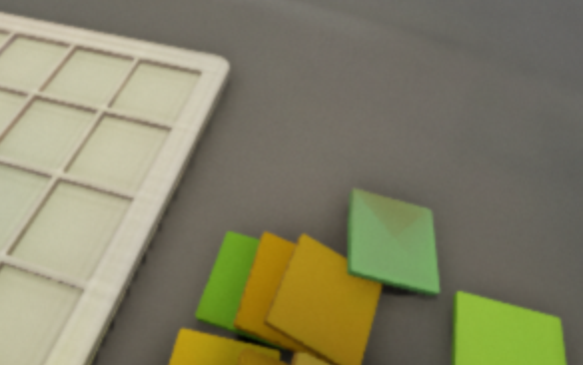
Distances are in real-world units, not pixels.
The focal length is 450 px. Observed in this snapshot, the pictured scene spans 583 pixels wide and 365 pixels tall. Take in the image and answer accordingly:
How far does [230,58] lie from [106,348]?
11.7 centimetres

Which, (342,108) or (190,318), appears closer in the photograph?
(190,318)

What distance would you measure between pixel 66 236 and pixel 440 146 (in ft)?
0.423

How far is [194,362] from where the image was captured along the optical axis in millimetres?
116

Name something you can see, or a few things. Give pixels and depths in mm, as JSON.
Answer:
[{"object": "green tile", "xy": [400, 244], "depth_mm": 136}]

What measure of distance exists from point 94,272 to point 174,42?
0.107 m

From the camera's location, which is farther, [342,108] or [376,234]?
[342,108]

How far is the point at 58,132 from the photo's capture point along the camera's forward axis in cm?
15.6

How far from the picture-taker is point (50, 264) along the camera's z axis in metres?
0.130

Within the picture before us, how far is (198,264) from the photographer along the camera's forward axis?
0.137 meters

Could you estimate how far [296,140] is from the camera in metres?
0.163

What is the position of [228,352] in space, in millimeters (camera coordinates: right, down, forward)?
(-16, 42, 118)

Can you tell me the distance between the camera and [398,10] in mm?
206

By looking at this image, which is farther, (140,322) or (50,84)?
(50,84)

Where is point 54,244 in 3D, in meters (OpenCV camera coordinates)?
(-0.072, 0.018, 0.134)

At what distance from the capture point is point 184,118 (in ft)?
0.521

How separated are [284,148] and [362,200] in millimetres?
36

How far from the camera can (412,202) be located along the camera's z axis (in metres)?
0.152
